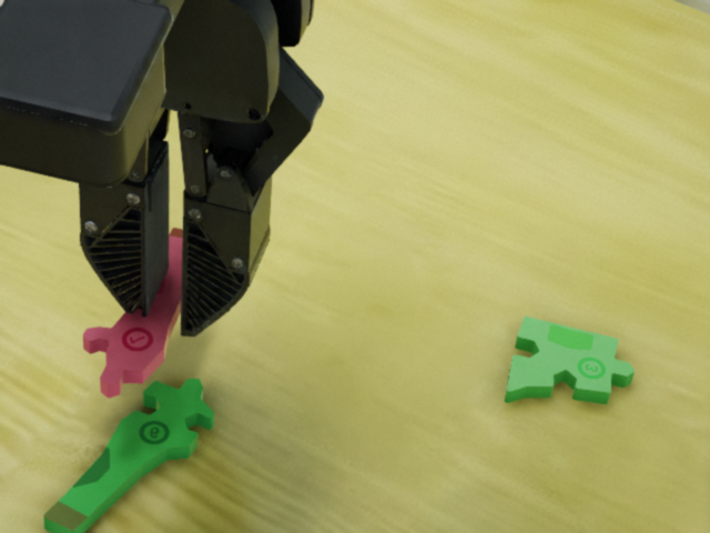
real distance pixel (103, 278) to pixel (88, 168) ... 20.2 cm
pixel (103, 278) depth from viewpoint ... 66.3 cm
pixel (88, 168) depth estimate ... 46.5 cm
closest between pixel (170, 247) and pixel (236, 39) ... pixel (236, 39)
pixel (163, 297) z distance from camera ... 67.9 cm
